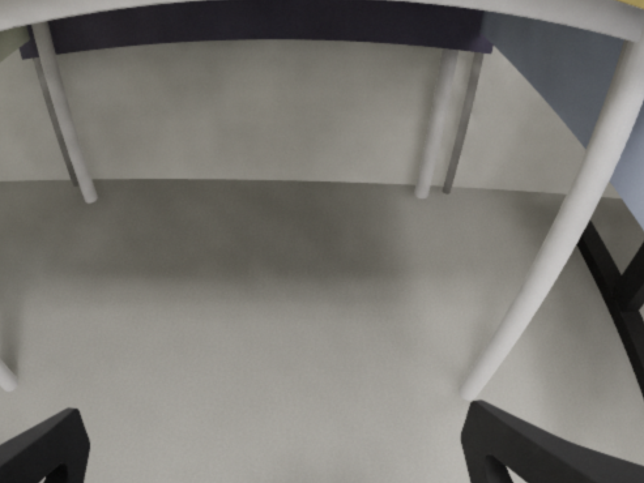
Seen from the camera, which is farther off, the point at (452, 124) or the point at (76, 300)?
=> The more distant is the point at (452, 124).
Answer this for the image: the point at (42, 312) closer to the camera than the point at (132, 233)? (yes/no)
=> yes
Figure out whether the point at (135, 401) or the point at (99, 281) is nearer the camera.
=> The point at (135, 401) is closest.
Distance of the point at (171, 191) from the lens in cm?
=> Its depth is about 118.8 cm.
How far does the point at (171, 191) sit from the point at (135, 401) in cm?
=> It comes to 63.2 cm.
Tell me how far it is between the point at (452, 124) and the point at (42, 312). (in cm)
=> 111.8 cm or so.
